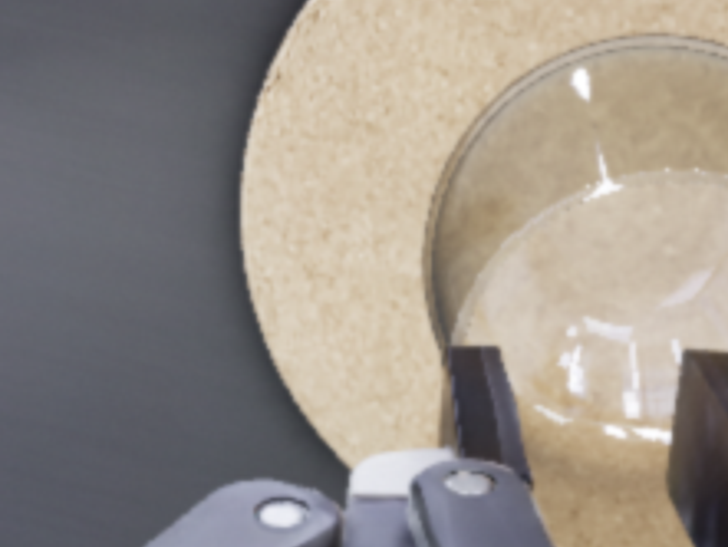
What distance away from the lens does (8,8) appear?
320mm

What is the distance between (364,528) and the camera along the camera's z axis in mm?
127

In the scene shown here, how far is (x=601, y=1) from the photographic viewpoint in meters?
0.287

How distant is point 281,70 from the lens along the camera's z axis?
30.4 cm

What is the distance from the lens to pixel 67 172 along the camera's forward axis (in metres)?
0.331

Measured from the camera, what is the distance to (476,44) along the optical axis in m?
0.295

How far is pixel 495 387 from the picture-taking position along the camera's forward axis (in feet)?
0.504

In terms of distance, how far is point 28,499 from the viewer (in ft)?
1.192

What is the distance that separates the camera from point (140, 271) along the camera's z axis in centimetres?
33.6
